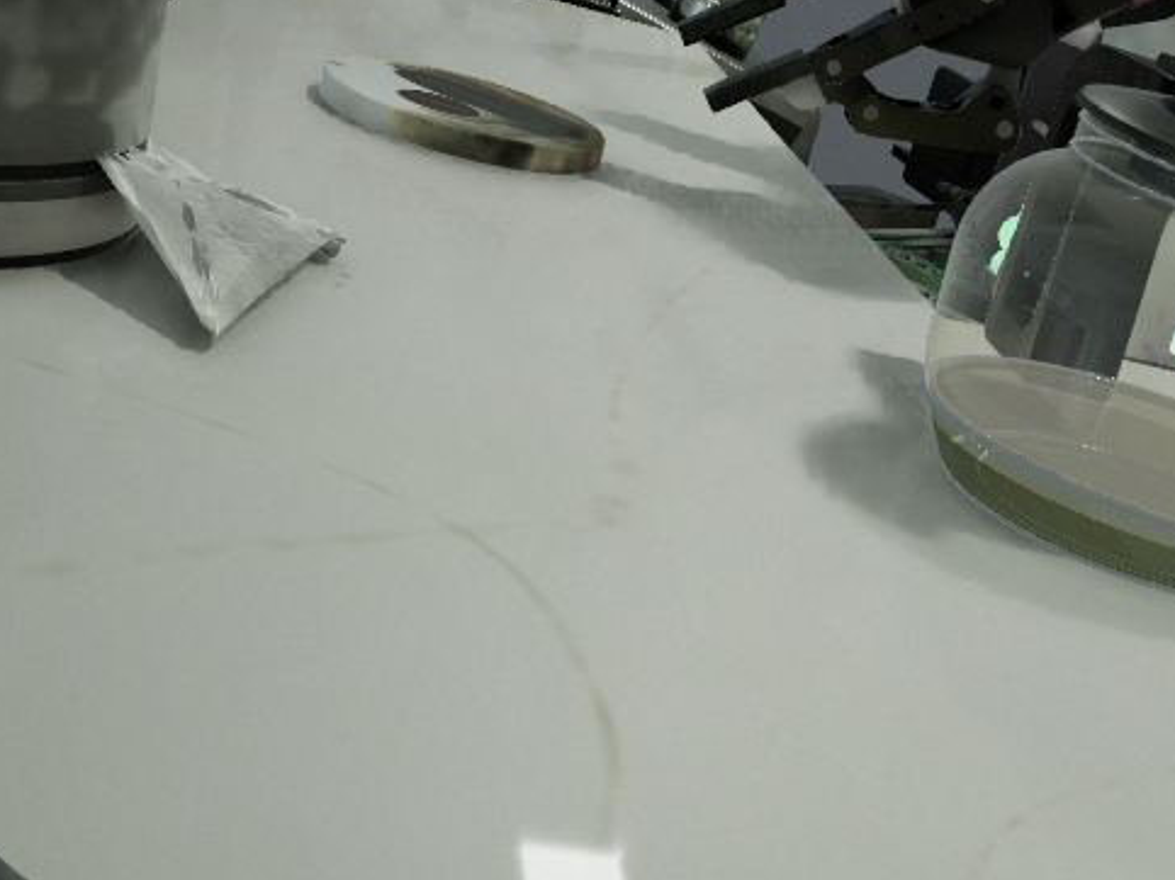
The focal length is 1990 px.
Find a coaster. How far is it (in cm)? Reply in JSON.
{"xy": [541, 137], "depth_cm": 67.9}
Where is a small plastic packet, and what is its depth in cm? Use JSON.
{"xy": [225, 227], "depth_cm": 46.6}
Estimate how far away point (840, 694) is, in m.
0.358
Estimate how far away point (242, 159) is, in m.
0.575
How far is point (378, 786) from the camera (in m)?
0.282
